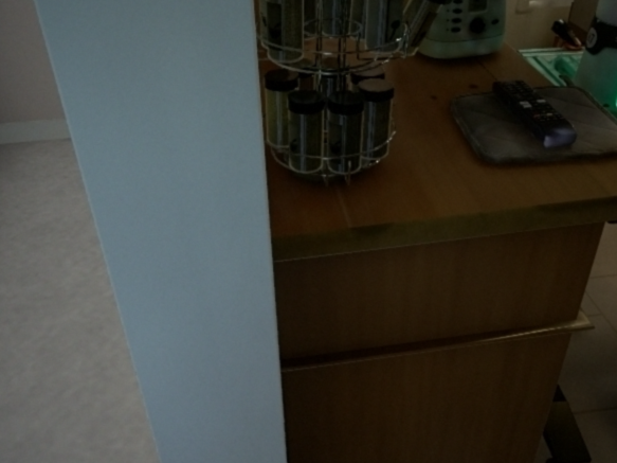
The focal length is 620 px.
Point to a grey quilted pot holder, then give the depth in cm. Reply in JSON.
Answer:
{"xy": [503, 145], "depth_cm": 82.5}

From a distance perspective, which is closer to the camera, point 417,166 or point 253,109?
point 253,109

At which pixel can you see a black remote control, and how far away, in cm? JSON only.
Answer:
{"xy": [527, 108], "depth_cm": 85.7}

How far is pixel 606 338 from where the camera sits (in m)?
1.764

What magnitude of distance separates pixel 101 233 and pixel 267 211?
0.455 feet

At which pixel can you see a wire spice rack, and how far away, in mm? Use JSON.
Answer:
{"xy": [321, 52], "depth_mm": 665}

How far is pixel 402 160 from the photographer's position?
83.3 cm

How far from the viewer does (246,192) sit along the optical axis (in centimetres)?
51.0

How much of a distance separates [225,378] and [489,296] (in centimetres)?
42.9

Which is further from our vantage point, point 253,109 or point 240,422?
point 240,422

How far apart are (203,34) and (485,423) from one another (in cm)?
87.0

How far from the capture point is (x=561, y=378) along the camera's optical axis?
1.651 meters

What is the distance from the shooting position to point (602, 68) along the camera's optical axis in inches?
43.77

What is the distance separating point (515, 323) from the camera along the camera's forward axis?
0.931m

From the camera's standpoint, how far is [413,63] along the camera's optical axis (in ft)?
3.614

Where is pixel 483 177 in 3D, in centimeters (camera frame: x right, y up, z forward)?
(21.9, 6.8, 79.0)

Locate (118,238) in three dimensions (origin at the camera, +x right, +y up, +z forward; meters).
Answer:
(-0.159, -0.006, 0.519)

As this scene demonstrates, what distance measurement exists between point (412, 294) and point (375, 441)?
1.078 feet

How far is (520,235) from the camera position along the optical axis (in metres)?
0.831

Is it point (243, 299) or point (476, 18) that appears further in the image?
point (476, 18)
